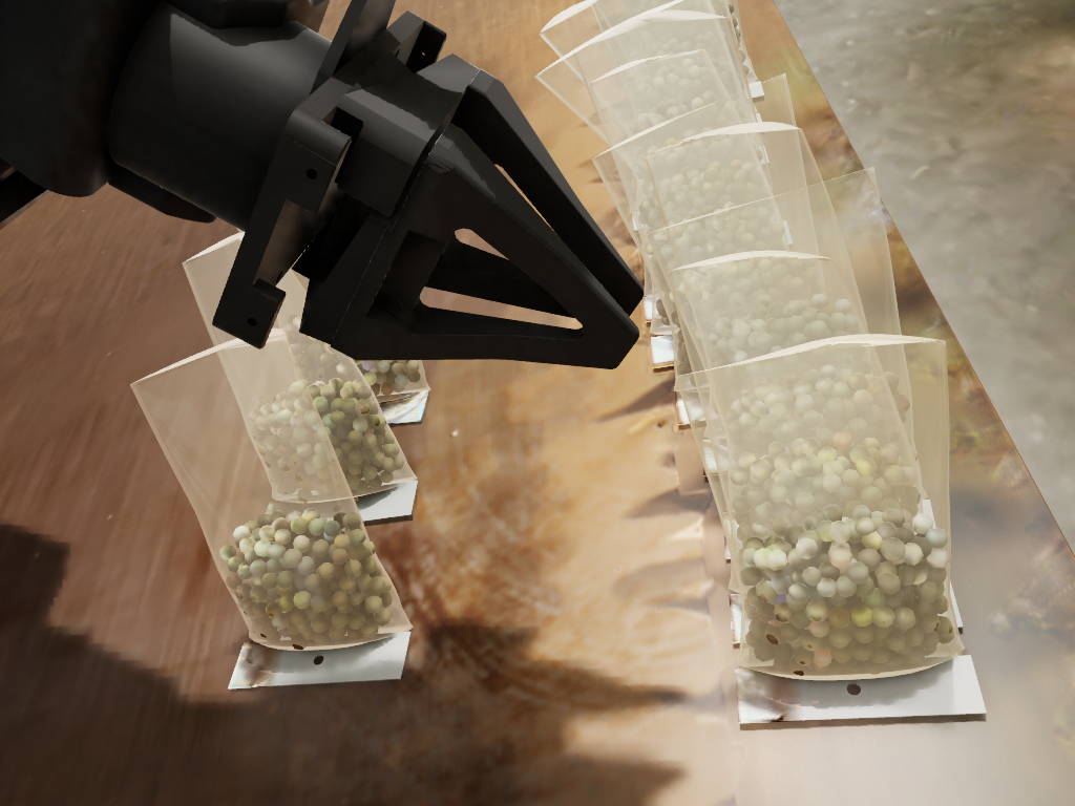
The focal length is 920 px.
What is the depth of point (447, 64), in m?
0.261
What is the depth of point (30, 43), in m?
0.210
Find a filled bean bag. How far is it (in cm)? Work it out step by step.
Location: (867, 528)
Edges: (727, 545), (949, 520)
Span in pixels = sqrt((949 - 727)^2 + (545 - 520)^2) = 223 px
True span: about 7.1 cm
Depth = focal length * true span / span in pixels = 920 * 7.1 / 223 = 29.3 cm
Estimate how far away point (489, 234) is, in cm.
23.1
